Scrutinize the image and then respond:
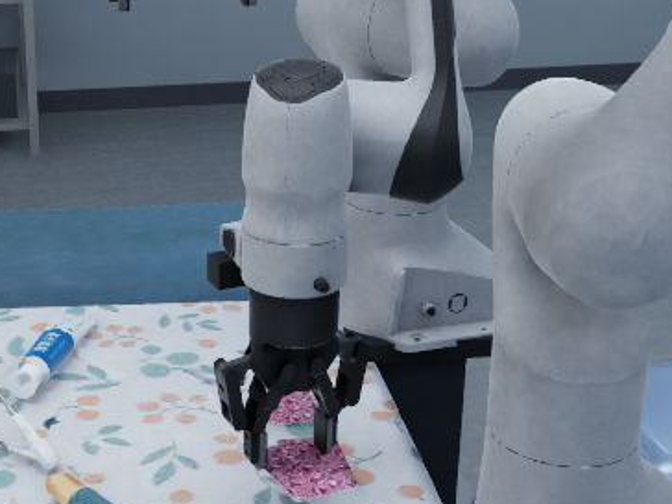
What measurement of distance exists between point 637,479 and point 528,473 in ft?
0.272

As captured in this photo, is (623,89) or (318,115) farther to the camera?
(318,115)

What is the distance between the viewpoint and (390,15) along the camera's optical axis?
4.428ft

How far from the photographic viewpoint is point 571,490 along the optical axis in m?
0.990

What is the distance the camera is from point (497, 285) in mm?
1005

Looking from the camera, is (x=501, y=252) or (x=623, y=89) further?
(x=501, y=252)

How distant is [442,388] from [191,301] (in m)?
0.307

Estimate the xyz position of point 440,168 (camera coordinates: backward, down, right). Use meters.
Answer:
(-1.112, -0.067, 0.084)

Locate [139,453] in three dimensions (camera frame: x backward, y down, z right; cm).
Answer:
(-126.5, 18.8, -18.4)

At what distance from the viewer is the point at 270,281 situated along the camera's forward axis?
1.082 m

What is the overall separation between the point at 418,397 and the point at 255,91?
55.9 centimetres

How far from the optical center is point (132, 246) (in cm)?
173.3

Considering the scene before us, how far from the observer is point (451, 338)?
1.467 meters

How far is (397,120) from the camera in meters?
1.110

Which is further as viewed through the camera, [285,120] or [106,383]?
[106,383]

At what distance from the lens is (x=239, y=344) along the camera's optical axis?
1484 millimetres

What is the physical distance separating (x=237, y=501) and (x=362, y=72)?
47.1cm

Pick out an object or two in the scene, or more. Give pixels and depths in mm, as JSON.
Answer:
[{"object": "pink card", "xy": [301, 471], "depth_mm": 1168}]
